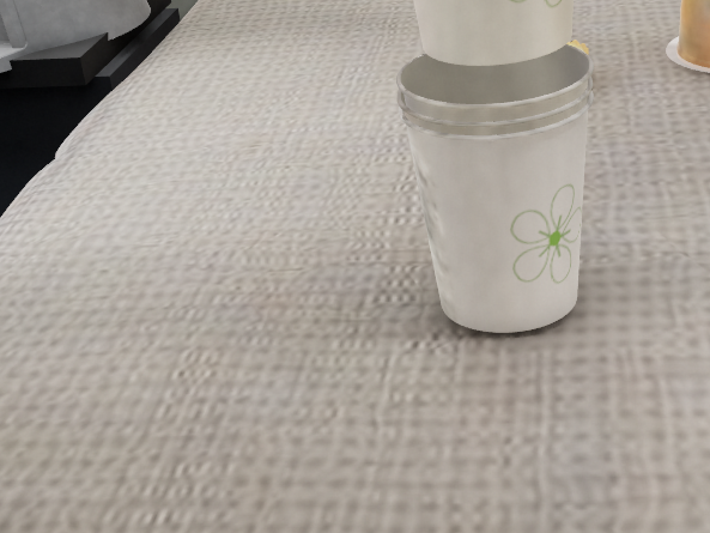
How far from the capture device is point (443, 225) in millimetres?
487

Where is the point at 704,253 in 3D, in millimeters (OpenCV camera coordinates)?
(141, -5, 541)

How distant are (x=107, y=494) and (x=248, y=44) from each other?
0.463 meters

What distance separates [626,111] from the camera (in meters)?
0.681

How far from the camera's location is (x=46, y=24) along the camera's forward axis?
0.835 metres

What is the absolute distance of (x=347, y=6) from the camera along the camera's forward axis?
35.66 inches

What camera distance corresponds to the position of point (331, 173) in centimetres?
65.4

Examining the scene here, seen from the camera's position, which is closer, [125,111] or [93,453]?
[93,453]

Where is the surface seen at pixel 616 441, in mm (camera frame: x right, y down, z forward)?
(84, 56, 436)

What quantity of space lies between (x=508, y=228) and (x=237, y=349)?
0.376 ft

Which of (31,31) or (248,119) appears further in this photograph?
(31,31)

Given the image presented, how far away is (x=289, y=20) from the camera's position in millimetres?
890

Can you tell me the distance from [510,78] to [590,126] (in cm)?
16.7

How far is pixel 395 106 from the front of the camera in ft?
2.384

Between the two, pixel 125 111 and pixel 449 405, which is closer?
pixel 449 405

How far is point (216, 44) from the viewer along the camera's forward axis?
0.859 metres

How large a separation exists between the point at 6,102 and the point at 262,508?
50.5 cm

